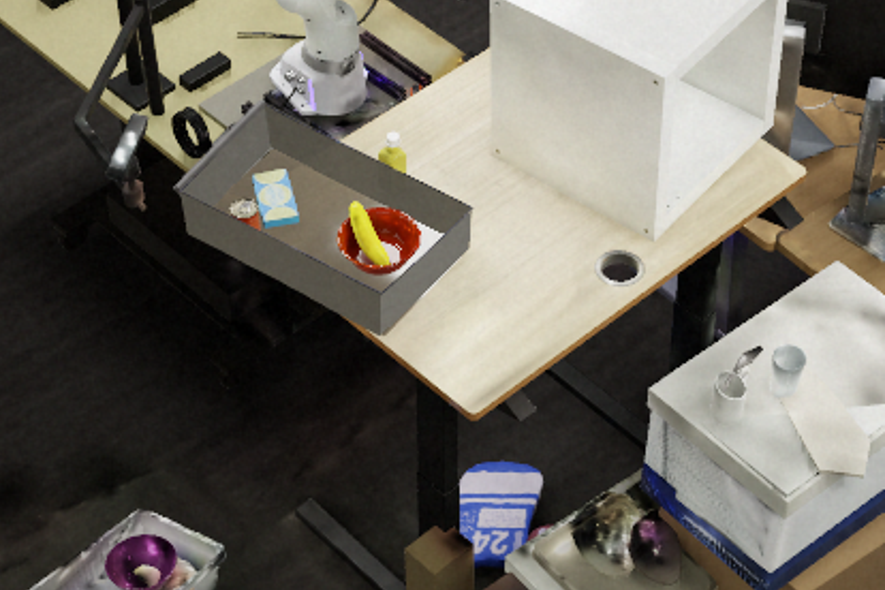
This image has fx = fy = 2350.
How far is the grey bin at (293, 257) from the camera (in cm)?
462.0
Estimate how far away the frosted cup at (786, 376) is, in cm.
425.7
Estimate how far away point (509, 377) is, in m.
4.235
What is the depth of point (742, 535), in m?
4.276
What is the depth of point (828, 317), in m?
4.358
